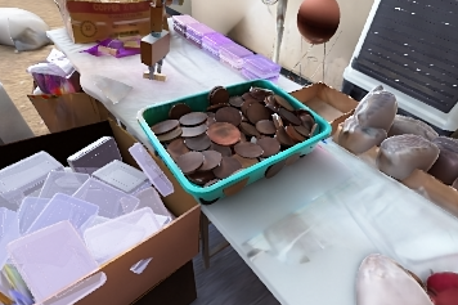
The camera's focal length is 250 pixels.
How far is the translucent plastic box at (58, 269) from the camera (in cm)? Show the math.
Real span ≈ 15.2 cm
Edges: (35, 231), (77, 300)
Span in pixels = √((77 - 35)² + (300 - 231)²) = 81 px
Depth = focal length × real span / span in pixels = 250 × 15.2 / 81 = 46.9 cm
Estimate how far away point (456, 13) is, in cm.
116.0
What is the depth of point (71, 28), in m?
1.179
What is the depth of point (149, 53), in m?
0.905
